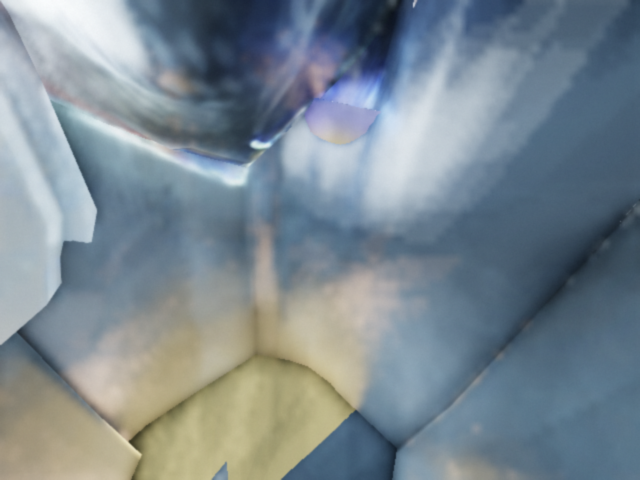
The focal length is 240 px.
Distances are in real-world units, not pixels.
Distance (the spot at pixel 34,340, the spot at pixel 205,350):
10.7 cm.
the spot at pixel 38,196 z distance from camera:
8.4 cm.
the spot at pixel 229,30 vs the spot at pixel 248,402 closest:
The spot at pixel 229,30.
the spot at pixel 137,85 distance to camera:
7.7 cm.
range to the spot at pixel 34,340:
10.3 cm.
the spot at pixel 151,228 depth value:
12.7 cm.
